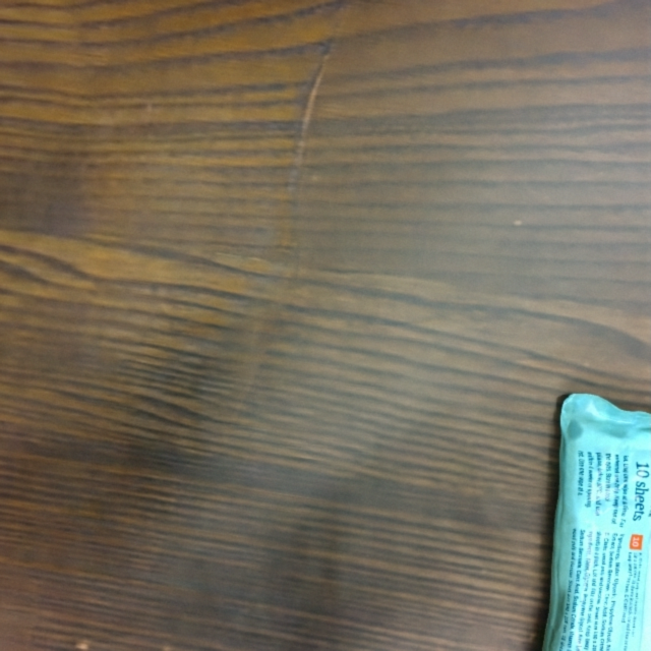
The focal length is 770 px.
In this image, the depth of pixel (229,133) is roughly 27 centimetres.
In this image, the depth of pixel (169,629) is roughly 28 centimetres.
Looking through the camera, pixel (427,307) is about 27 centimetres away.
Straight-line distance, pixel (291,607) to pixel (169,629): 5 centimetres.
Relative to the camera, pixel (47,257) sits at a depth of 28 centimetres.
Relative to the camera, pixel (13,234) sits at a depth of 28 centimetres.
